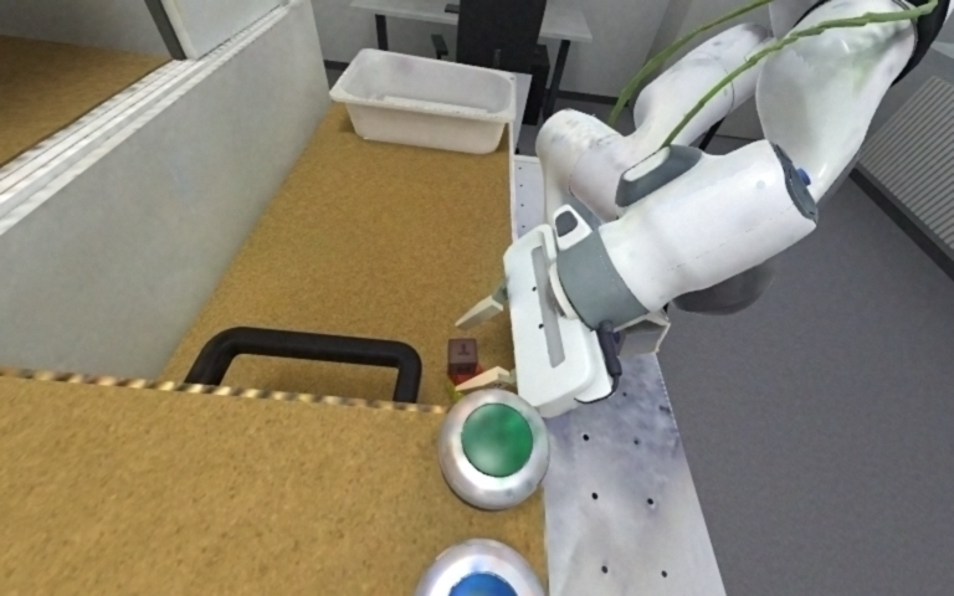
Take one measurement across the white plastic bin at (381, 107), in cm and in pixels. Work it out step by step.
Real size ≈ 40.7 cm
Edges: (333, 87), (515, 118)
Apparent size = √((515 - 333)² + (118 - 87)²) = 185 px
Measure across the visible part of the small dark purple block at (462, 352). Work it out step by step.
Real size ≈ 4.4 cm
Edges: (462, 337), (462, 374)
Apparent size = 374 - 337 = 37 px
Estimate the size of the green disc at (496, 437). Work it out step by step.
Real size ≈ 4.2 cm
Edges: (496, 404), (496, 476)
Apparent size = 476 - 404 = 72 px
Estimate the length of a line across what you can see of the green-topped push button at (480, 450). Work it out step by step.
Real size ≈ 6.9 cm
Edges: (438, 450), (550, 450)
Apparent size = 550 - 438 = 112 px
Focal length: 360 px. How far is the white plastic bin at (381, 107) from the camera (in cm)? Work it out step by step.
Distance = focal length × real size / apparent size = 360 × 40.7 / 185 = 79.2 cm
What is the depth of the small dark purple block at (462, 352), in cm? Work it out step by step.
Distance = focal length × real size / apparent size = 360 × 4.4 / 37 = 42.8 cm
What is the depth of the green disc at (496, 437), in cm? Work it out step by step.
Distance = focal length × real size / apparent size = 360 × 4.2 / 72 = 21.0 cm
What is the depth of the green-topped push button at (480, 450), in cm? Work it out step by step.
Distance = focal length × real size / apparent size = 360 × 6.9 / 112 = 22.2 cm
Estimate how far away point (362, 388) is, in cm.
49.5
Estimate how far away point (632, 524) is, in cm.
60.7
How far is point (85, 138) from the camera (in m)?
0.383
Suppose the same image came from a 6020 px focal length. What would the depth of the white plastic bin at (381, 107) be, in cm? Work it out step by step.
Distance = focal length × real size / apparent size = 6020 × 40.7 / 185 = 1324.4 cm
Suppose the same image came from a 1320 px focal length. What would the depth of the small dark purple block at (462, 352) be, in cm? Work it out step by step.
Distance = focal length × real size / apparent size = 1320 × 4.4 / 37 = 157.0 cm
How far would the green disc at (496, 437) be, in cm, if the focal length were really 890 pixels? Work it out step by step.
Distance = focal length × real size / apparent size = 890 × 4.2 / 72 = 51.9 cm
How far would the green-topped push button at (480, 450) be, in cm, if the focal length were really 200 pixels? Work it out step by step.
Distance = focal length × real size / apparent size = 200 × 6.9 / 112 = 12.3 cm
